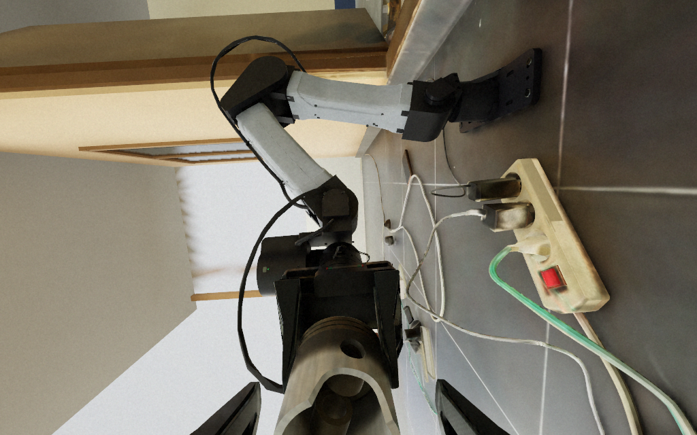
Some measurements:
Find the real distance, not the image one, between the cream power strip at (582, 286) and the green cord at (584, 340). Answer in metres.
My estimate is 0.05 m.
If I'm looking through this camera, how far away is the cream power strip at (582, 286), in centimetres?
25 cm or so.
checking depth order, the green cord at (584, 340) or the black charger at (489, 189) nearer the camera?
That would be the green cord.
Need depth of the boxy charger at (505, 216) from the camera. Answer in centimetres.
Maybe 30 cm.
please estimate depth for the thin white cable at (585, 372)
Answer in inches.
The camera is 10 in from the thin white cable at (585, 372).
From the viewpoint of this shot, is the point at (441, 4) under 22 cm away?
No.
